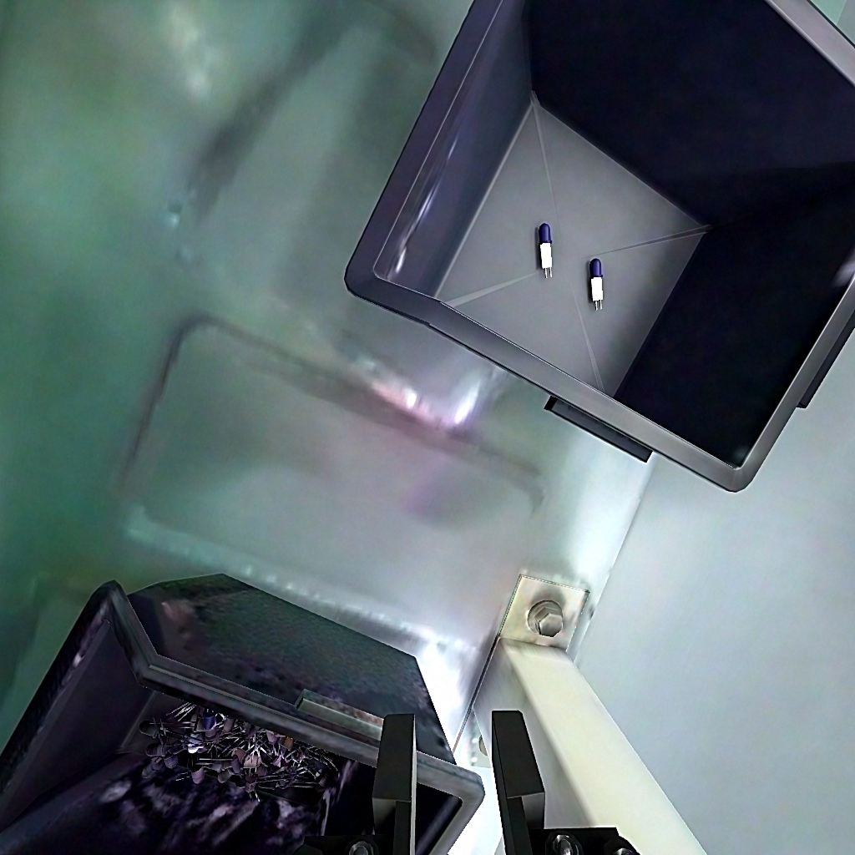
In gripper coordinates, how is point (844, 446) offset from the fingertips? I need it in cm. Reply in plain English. 24.1 cm right, 3.2 cm up and 15.5 cm forward in the gripper frame.
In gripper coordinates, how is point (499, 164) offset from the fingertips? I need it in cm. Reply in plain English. 2.4 cm right, 16.7 cm up and 11.4 cm forward in the gripper frame.
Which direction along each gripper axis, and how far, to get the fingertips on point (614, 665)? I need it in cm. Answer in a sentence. Measured from the fingertips in the gripper frame, point (614, 665) lies 10.5 cm right, 9.7 cm down and 12.7 cm forward.
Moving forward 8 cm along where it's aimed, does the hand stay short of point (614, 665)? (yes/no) yes
